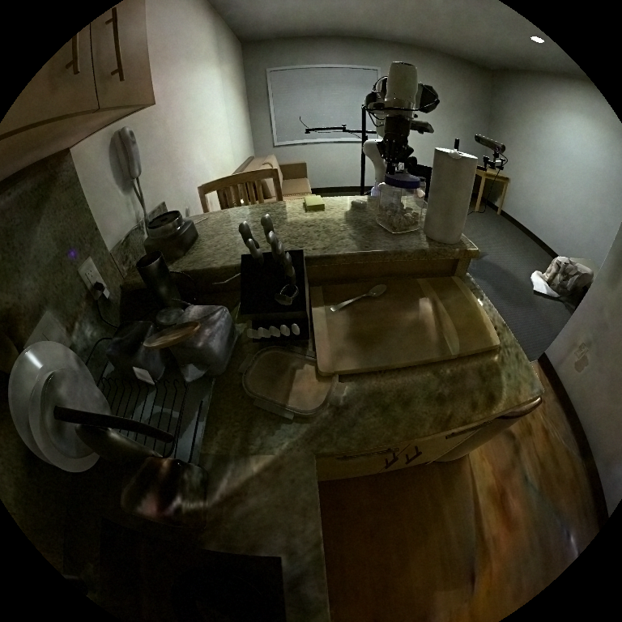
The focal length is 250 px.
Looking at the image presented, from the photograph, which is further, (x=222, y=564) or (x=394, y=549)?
(x=394, y=549)

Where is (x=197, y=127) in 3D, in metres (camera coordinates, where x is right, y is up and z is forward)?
(-0.757, 1.220, 1.230)

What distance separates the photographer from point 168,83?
0.775m

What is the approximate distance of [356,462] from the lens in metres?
0.669

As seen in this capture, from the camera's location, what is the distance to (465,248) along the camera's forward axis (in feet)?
2.185

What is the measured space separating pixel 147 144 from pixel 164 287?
2.486ft

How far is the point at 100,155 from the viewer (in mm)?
494

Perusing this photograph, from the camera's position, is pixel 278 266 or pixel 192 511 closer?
pixel 192 511

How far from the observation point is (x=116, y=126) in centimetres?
52.5

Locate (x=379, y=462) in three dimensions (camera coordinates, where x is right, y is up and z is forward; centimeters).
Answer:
(23.7, -52.6, 73.5)

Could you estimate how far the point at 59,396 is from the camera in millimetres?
240

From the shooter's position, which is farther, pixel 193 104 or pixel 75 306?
pixel 193 104

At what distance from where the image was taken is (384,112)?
1.691 ft

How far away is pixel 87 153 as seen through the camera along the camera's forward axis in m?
0.430

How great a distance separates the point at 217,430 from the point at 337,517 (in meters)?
0.914

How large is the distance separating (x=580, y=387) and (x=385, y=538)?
1539mm

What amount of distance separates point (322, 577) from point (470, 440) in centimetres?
80.6
